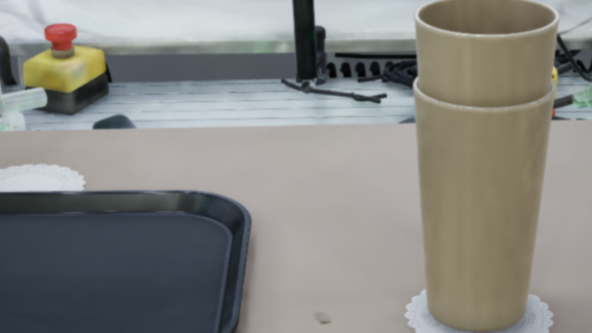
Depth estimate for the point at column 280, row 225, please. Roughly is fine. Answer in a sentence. The camera is 1.1 metres from the point at column 280, row 225.
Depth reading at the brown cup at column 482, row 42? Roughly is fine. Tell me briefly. Looks like 0.8 metres.
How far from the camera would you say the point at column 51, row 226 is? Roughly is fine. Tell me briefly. Roughly 1.1 metres from the viewpoint.
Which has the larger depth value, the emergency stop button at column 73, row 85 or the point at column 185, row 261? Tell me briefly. The emergency stop button at column 73, row 85, by depth.
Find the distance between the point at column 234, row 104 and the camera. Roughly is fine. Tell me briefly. Roughly 1.7 metres from the viewpoint.
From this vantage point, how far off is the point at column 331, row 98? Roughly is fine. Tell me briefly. 1.7 metres.
